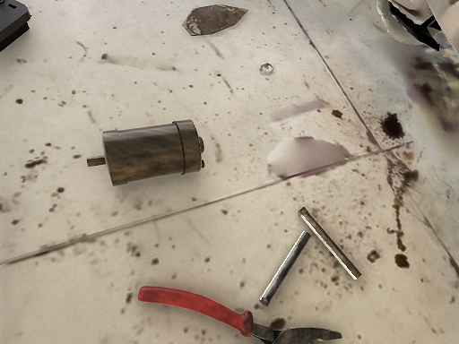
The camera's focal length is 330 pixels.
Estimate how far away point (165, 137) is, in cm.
29.7
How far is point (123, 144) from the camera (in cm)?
28.6
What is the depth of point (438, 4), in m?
0.33
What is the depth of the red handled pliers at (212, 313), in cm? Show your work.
True size ≈ 14.9 cm
Opposite edges: (138, 293), (312, 340)
Size in pixels = √((312 − 138)² + (340 − 293)²) = 180 px
Distance from the camera = focal length × true size ÷ size in pixels = 330 × 14.9 ÷ 180 = 27.3 cm
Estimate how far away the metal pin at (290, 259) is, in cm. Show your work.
True size ≈ 8.2 cm
Opposite edges: (262, 304), (307, 232)
Size in pixels = √((307 − 262)² + (304 − 232)²) = 85 px
Distance from the camera = focal length × true size ÷ size in pixels = 330 × 8.2 ÷ 85 = 31.8 cm
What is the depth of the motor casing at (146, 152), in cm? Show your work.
True size ≈ 10.5 cm
Opposite edges: (87, 161), (204, 145)
Size in pixels = √((204 − 87)² + (161 − 145)²) = 118 px
Distance from the camera = focal length × true size ÷ size in pixels = 330 × 10.5 ÷ 118 = 29.4 cm
